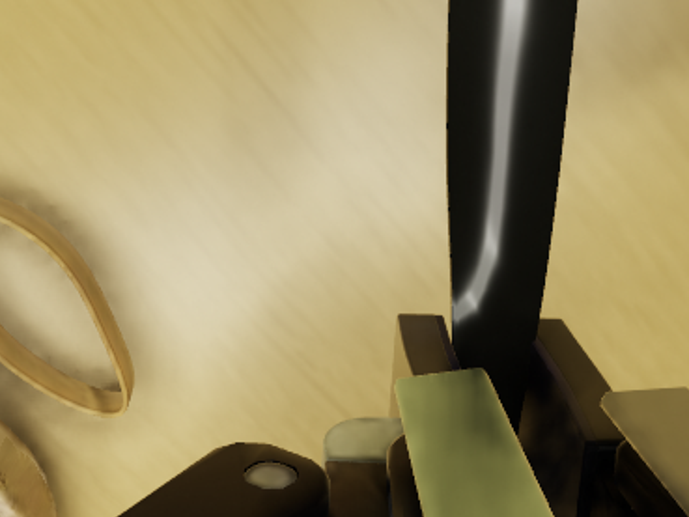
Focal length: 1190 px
(1) Give the depth of the surface at column 402, row 88 relative to the camera.
Solution: 24.2 centimeters
(2) Give the depth of the surface at column 135, row 484 relative to the camera.
Solution: 26.5 centimeters
(3) Give the depth of the surface at column 359, row 297 relative to the camera.
Solution: 25.5 centimeters
(4) Give the depth of the surface at column 167, row 226 relative to the camera.
Solution: 24.7 centimeters
(5) Give the depth of the surface at column 40, row 217 relative to the camera.
Solution: 24.2 centimeters
